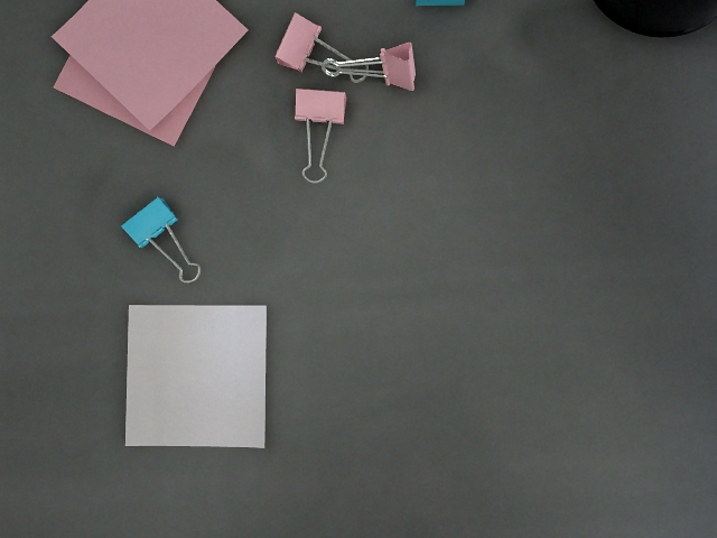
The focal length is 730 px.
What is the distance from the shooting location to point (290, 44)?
37.7 cm

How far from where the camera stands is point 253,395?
0.37 m

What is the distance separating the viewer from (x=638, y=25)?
0.37m

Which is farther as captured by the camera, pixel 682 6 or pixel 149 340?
pixel 149 340

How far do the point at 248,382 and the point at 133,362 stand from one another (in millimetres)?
60

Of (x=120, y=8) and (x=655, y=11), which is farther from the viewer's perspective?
(x=120, y=8)

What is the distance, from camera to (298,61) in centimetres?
38.0

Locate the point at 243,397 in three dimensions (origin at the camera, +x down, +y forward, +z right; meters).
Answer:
(0.066, 0.374, -0.059)

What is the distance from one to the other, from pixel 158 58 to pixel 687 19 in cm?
26.7

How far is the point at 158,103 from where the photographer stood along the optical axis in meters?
0.38

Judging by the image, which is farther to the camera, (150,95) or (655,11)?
(150,95)

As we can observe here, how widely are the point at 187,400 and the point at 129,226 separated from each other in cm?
9.4

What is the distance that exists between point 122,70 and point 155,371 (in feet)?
0.52

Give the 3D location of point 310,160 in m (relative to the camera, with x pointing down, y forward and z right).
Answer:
(-0.056, 0.380, -0.025)

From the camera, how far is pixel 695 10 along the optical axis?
1.126 ft

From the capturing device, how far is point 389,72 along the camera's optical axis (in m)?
0.37

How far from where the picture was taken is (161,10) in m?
0.39
